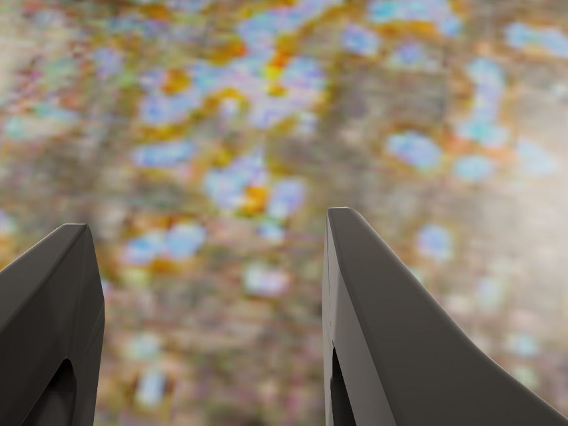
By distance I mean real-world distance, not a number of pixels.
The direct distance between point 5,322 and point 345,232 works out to 0.03m.
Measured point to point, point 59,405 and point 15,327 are 0.02m apart.
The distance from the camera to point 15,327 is 0.06m.
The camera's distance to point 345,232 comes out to 0.07m.
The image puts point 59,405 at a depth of 0.08m.
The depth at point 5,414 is 0.06m.
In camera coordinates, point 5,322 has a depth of 0.06m.
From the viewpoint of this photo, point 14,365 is 0.06m away.
